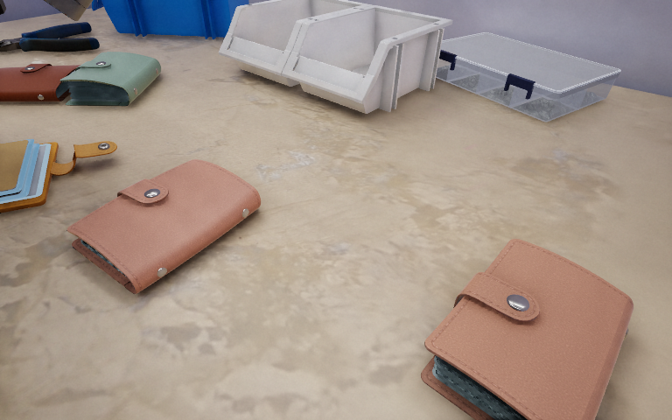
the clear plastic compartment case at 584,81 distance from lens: 45.0 centimetres
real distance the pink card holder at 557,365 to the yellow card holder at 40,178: 38.6 centimetres
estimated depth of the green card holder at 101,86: 45.2 centimetres
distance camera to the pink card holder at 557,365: 18.4 centimetres
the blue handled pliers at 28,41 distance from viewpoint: 60.4 centimetres
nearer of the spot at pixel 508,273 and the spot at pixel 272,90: The spot at pixel 508,273
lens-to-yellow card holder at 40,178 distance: 33.2 centimetres
